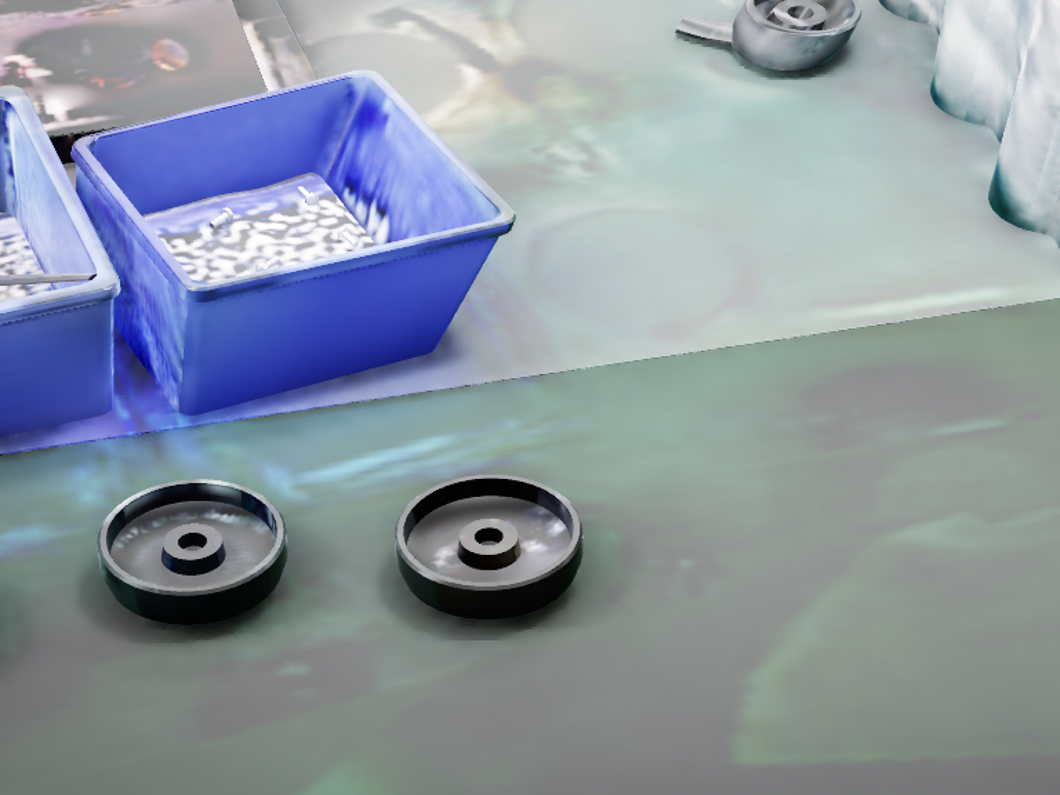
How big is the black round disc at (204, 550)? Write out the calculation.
Physical span ≈ 6.3 cm
Endpoints: (99, 559), (286, 544)
Span in the image = sqrt((286 - 99)^2 + (559 - 544)^2) = 188 px
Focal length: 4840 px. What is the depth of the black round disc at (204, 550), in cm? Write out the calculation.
Depth = focal length * physical span / span in the image = 4840 * 6.3 / 188 = 162.2 cm
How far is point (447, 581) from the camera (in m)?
1.620
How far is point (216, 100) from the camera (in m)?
1.853
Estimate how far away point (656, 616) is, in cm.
163.6
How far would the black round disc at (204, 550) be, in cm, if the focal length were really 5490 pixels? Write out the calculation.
Depth = focal length * physical span / span in the image = 5490 * 6.3 / 188 = 184.0 cm
